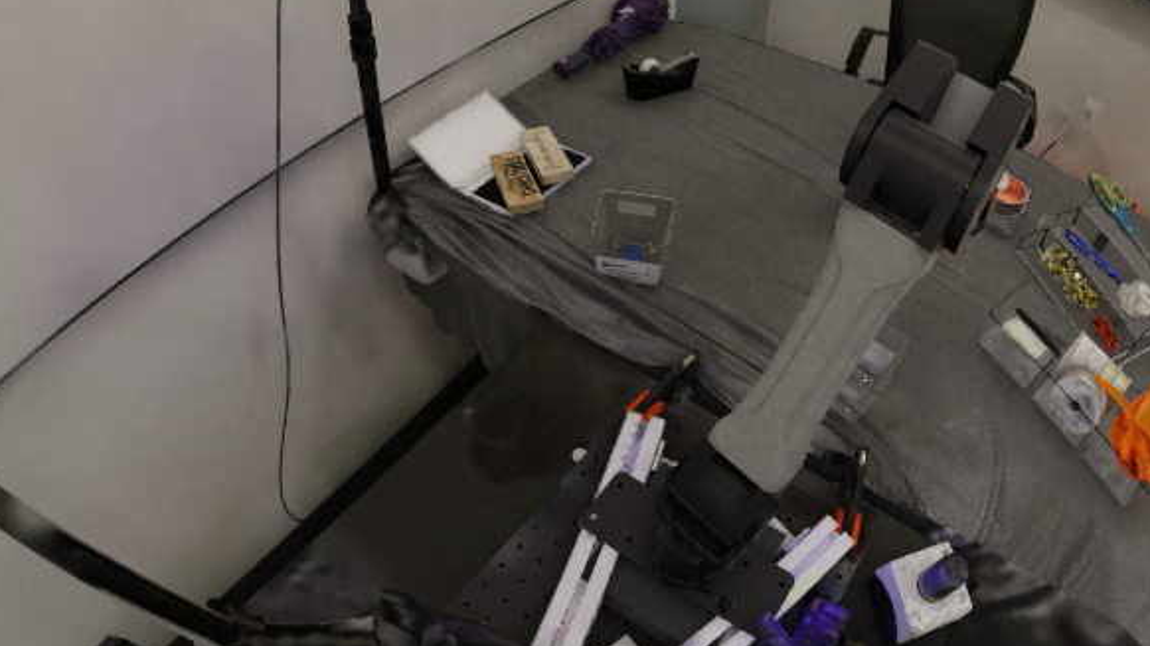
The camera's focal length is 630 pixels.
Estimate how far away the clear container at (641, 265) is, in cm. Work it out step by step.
Actual span ≈ 10.8 cm
Edges: (588, 231), (671, 243)
Span in the image = √((671 − 588)² + (243 − 231)²) = 84 px
Distance = focal length × actual span / span in the image = 630 × 10.8 / 84 = 81.0 cm
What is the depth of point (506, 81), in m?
1.170
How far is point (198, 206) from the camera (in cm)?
77.6
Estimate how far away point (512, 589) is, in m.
0.545
